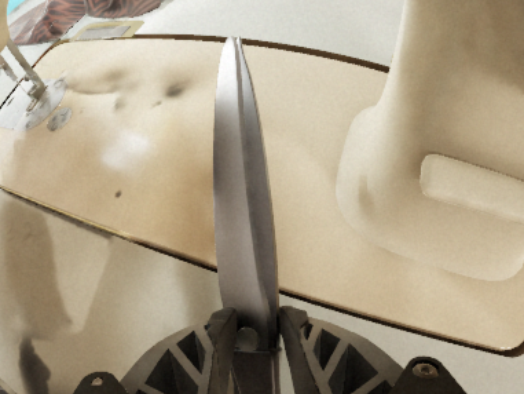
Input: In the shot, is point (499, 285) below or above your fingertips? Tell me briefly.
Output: Point (499, 285) appears above the fingertips in the shot.
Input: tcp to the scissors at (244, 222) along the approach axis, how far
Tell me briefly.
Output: The scissors at (244, 222): 0.3 inches.
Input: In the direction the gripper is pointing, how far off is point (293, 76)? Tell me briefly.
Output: Looks like 5.0 inches.
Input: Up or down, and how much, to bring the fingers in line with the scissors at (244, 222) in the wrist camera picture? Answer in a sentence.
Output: I'd say 1.5 inches up.
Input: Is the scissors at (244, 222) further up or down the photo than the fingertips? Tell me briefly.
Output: In the photo, the scissors at (244, 222) appears further up.
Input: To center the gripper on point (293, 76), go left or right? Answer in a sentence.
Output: I'd say right.
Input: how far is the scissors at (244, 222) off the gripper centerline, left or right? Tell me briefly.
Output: Best guess: 0.1 inches to the left.
